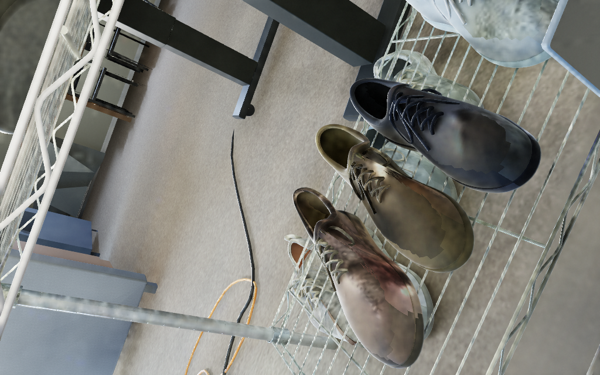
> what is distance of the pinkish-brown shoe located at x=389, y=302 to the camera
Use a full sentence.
The range from the camera to the pinkish-brown shoe located at x=389, y=302 is 48.4 centimetres.
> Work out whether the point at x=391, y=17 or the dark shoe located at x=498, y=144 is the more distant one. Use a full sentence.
Of the point at x=391, y=17 and the dark shoe located at x=498, y=144, the one with the larger depth is the point at x=391, y=17.
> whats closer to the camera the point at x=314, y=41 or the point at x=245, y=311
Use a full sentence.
When the point at x=314, y=41 and the point at x=245, y=311 are compared by distance to the camera, the closer is the point at x=314, y=41.
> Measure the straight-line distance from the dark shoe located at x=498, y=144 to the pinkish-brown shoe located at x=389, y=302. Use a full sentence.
The direct distance between the dark shoe located at x=498, y=144 and the pinkish-brown shoe located at x=389, y=302 works out to 21.0 centimetres.
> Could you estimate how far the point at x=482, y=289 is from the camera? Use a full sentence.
The camera depth at the point at x=482, y=289 is 61.0 centimetres.
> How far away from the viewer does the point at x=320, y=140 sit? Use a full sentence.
The point at x=320, y=140 is at a depth of 63.8 centimetres.
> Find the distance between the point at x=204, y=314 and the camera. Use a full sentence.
The camera is separated from the point at x=204, y=314 by 142.9 centimetres.
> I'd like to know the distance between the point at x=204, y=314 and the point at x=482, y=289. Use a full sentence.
Taking depth into account, the point at x=204, y=314 and the point at x=482, y=289 are 105.1 centimetres apart.
